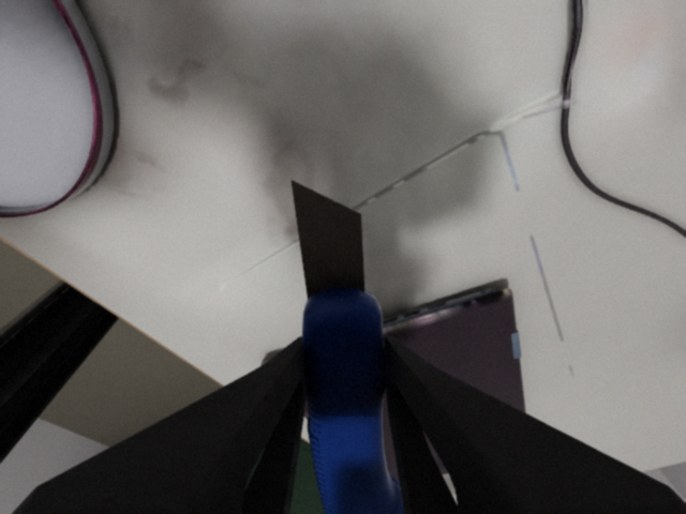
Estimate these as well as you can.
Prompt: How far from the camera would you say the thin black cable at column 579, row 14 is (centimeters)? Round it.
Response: 15 cm.

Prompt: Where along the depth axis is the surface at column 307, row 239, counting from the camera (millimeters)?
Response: 82 mm.

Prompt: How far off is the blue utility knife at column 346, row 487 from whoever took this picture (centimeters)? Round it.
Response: 12 cm.

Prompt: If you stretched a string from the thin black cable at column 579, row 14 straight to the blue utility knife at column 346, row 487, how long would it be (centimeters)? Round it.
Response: 25 cm.

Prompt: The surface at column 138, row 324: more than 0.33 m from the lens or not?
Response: No.

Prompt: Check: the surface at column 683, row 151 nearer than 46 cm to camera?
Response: Yes.

